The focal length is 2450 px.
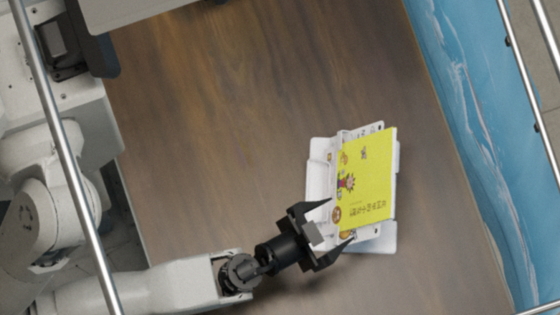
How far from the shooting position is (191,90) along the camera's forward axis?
4540 millimetres

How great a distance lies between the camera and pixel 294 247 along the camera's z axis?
4.248 m

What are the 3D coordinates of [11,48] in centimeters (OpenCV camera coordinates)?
(-42.1, -17.0, 382.7)

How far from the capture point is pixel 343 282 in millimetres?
4463

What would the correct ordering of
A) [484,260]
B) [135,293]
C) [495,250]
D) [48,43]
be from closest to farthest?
[48,43], [135,293], [484,260], [495,250]

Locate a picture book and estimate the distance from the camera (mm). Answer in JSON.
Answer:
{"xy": [374, 174], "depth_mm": 4335}

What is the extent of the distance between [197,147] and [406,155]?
1.266ft

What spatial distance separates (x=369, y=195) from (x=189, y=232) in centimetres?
36.1

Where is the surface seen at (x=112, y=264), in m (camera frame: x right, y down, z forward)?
(-0.340, 0.217, 4.965)

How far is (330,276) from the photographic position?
4.466 metres

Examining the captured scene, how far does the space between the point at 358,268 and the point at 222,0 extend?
0.547 m

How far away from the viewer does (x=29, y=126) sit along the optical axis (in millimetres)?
3834

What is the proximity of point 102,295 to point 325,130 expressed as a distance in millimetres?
587

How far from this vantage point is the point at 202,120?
14.857 feet

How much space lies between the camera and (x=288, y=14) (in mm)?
4569

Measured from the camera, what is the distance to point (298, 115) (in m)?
4.529

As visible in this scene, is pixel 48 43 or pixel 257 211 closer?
pixel 48 43

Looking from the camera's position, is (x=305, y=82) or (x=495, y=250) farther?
(x=495, y=250)
